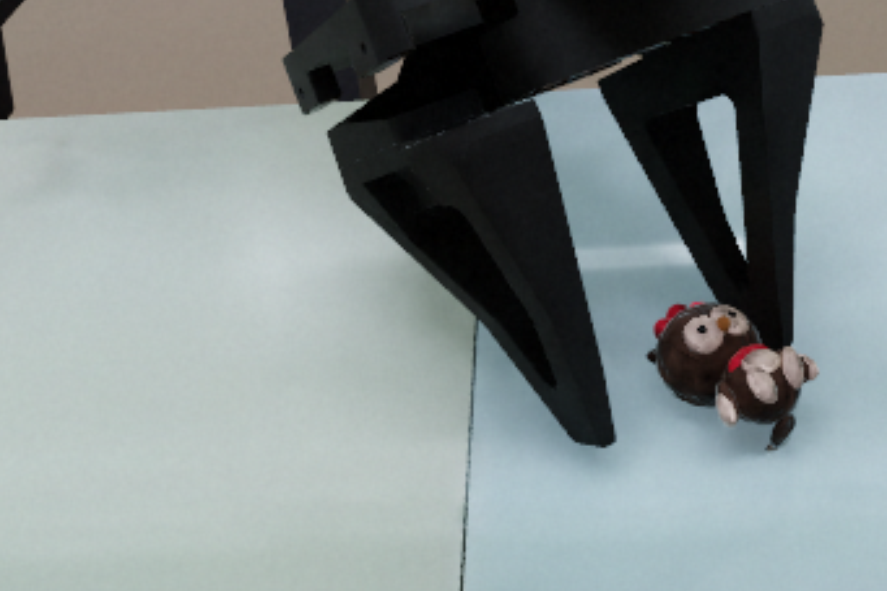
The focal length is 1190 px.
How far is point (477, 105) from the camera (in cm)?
23.9
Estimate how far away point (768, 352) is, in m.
0.248
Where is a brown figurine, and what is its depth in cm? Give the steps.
Location: (703, 350)
Edge pixels: (655, 325), (796, 406)
Size in the image = √((796 - 655)² + (406 - 325)²) = 163 px
Actual size ≈ 3.6 cm
Distance from the camera = focal length · actual size / size in the image = 1190 · 3.6 / 163 = 26.3 cm
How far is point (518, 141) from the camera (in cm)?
21.9
